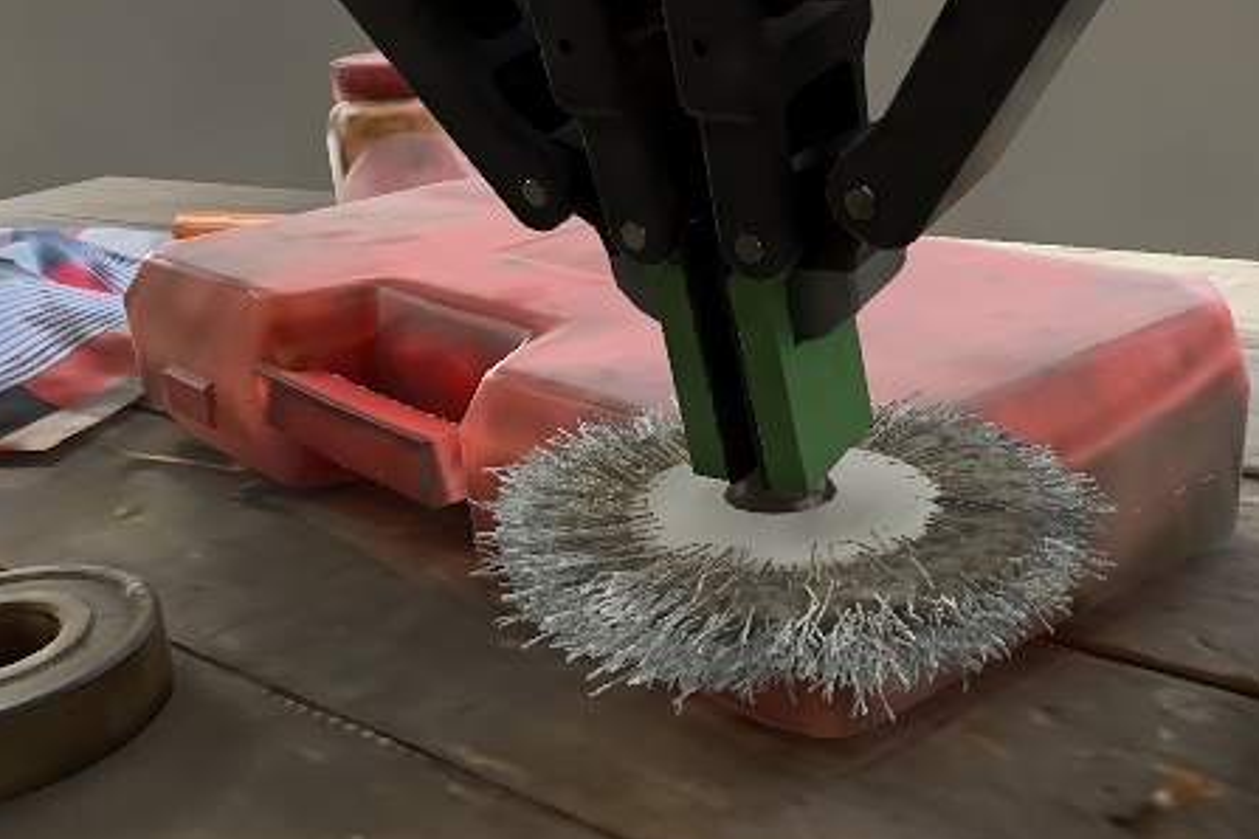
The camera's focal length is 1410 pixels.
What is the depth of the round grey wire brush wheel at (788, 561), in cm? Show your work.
Real span ≈ 9.0 cm
Opposite edges: (510, 579), (1089, 543)
Apparent span = √((1089 − 510)² + (579 − 543)²) = 580 px
Distance = focal length × real span ÷ apparent span = 1410 × 9.0 ÷ 580 = 21.9 cm
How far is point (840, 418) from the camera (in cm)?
22.5
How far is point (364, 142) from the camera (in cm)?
83.5
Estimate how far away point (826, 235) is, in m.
0.196
